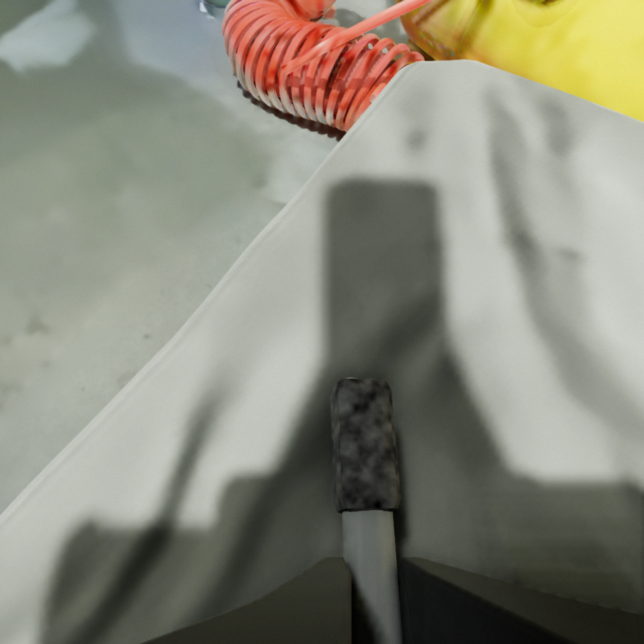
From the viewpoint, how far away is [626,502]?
0.082m

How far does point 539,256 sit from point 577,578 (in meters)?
0.063

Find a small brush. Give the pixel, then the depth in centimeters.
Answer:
(363,431), 7.2 centimeters

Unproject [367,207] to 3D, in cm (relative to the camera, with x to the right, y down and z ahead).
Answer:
(1.1, -2.6, 11.3)

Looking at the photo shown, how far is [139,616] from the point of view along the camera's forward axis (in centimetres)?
7.4

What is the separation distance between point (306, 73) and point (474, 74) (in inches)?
18.86

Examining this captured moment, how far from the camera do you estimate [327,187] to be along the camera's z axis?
117 millimetres

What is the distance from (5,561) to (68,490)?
1.3 cm

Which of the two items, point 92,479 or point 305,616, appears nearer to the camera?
point 305,616

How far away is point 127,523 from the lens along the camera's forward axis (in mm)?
80

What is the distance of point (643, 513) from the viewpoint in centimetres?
8.2

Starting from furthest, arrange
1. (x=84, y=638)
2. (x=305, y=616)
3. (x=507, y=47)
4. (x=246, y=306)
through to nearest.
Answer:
1. (x=507, y=47)
2. (x=246, y=306)
3. (x=84, y=638)
4. (x=305, y=616)

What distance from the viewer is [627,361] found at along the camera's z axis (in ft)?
0.316

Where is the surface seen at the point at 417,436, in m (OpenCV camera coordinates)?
(0.017, 0.020, 0.087)

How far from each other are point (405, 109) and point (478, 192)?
0.032 m

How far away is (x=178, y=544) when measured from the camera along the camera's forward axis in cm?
7.8

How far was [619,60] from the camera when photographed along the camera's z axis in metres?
0.349
